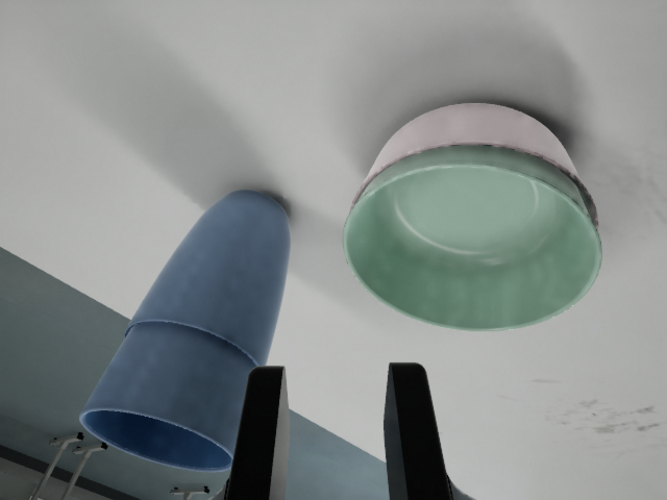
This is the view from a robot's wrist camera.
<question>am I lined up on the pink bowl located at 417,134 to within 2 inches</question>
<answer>yes</answer>
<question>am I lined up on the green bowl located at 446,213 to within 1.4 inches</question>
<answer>no</answer>
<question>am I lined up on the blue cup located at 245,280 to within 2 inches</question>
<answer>no</answer>
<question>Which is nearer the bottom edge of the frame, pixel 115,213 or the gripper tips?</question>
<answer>The gripper tips are closer to the bottom edge than pixel 115,213.</answer>
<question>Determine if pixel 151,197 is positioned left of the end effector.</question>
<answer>yes</answer>
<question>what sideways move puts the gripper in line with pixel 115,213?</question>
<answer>To be in line with pixel 115,213, the fingertips should slide 6.4 inches to the left.</answer>
